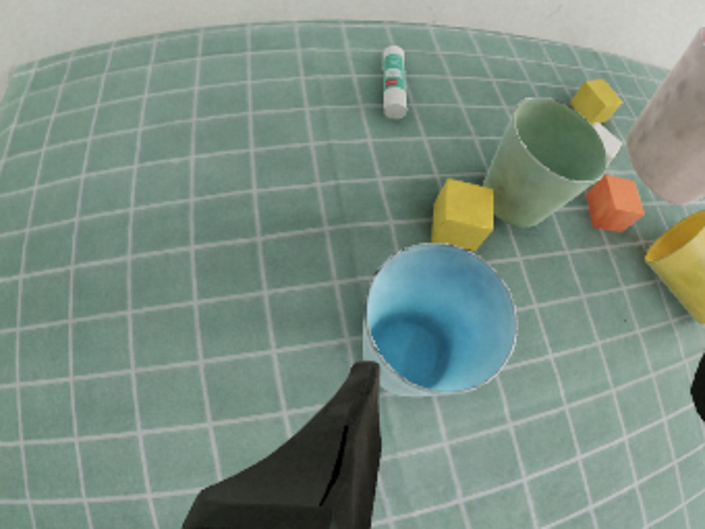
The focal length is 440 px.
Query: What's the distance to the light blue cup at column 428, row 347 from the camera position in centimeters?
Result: 27.8
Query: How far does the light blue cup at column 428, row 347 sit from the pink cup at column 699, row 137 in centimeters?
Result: 20.3
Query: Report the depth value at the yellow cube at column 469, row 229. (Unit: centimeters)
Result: 28.9
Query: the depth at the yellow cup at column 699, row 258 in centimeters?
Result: 27.1
